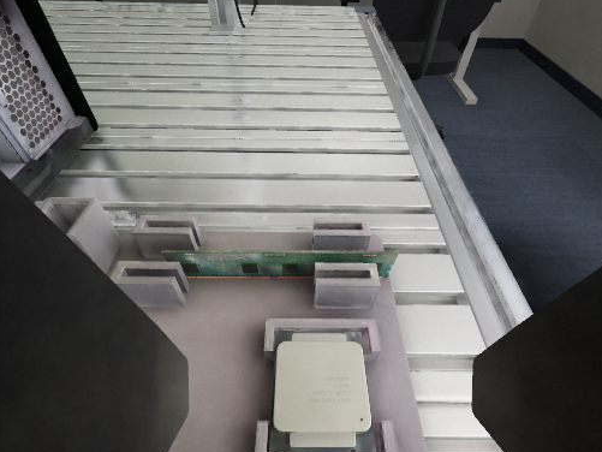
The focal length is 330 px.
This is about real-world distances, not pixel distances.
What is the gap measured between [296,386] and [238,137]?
0.820 feet

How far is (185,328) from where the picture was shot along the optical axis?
18.3 centimetres

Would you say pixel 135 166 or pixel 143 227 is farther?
pixel 135 166

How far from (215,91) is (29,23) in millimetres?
179

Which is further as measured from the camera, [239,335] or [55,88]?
[55,88]

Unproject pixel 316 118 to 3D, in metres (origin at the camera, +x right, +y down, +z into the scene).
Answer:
(0.017, -0.118, 0.356)

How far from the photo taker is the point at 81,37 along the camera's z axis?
0.510m

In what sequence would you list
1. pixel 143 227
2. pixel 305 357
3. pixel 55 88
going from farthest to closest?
pixel 55 88 → pixel 143 227 → pixel 305 357

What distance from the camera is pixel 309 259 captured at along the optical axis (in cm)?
18.8

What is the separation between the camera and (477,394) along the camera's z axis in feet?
0.210

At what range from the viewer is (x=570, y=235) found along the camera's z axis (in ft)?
4.470

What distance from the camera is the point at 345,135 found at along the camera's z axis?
0.334 m

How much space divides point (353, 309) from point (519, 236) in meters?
1.458

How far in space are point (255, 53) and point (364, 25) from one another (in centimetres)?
22.4

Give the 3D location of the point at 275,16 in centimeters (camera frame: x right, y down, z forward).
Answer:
(-4.6, -38.7, 60.1)

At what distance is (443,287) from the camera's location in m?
0.212

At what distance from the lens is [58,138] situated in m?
0.288

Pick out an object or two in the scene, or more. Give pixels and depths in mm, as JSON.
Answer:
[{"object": "silver cpu chip", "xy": [316, 392], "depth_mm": 147}, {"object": "green ram stick", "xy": [303, 261], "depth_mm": 191}]
